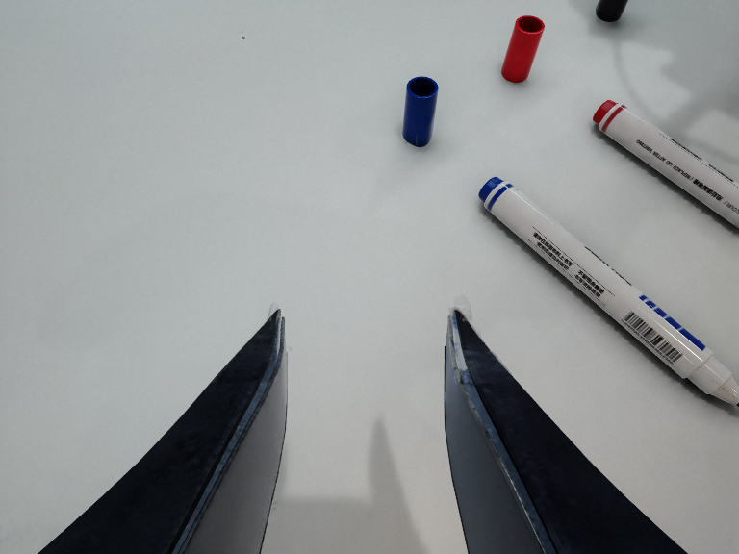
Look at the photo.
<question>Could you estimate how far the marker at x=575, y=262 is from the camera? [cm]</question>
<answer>about 21.7 cm</answer>
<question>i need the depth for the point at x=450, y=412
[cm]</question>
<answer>about 9.3 cm</answer>
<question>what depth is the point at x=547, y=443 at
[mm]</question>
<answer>about 71 mm</answer>
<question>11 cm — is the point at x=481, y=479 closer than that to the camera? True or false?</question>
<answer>true</answer>
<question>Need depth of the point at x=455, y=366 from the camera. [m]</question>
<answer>about 0.088 m</answer>
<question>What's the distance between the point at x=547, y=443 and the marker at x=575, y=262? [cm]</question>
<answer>about 16.0 cm</answer>
